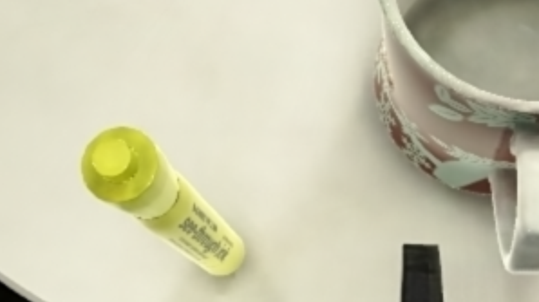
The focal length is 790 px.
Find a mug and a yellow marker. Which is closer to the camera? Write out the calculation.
Mug: pixel (536, 6), depth: about 30.3 cm
Yellow marker: pixel (203, 241), depth: about 23.8 cm
Compare the depths: 23.8 < 30.3
Closer: yellow marker
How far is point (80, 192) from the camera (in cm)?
30.1
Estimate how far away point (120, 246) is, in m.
0.295
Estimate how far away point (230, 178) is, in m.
0.299
